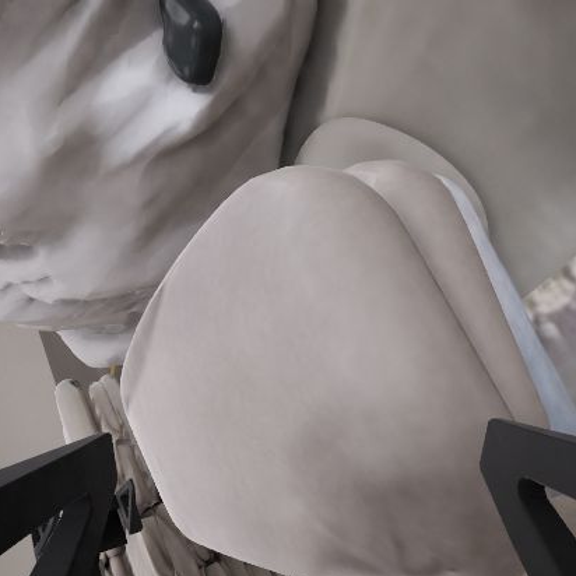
1. Tell me how to nudge the arm so it's aiming right at pixel 400,125. Tell me briefly.
Approximately 9.1 centimeters right and 10.0 centimeters up.
2. how much to move the arm left or right and up or down so it lines up with pixel 313,319
Tell me briefly.
1.1 centimeters right and 0.9 centimeters up.
3. If the hand keeps moving straight where it points, how far until the fingertips are level with the cushion located at 329,357? Tell me briefly.
That'd be 6.9 centimeters.
4. Left or right of the claw is the cushion located at 329,357? Tell me briefly.
Easy: right.
5. What's the approach distance from the fingertips to pixel 313,319? Tell me briefly.
7.5 centimeters more.
